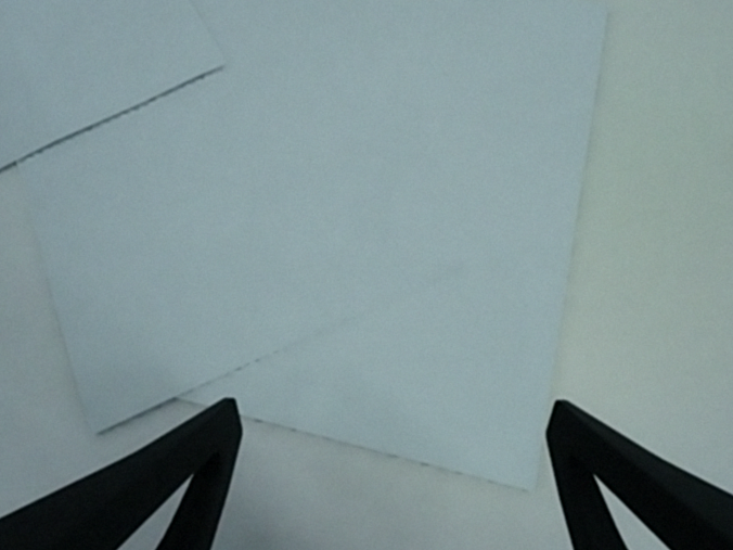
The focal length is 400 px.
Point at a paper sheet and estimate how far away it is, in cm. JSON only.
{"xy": [274, 243], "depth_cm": 21.6}
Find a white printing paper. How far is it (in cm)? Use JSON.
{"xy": [486, 101], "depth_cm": 23.9}
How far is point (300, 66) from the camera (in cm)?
24.4
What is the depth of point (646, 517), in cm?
7.3
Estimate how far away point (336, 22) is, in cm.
25.3
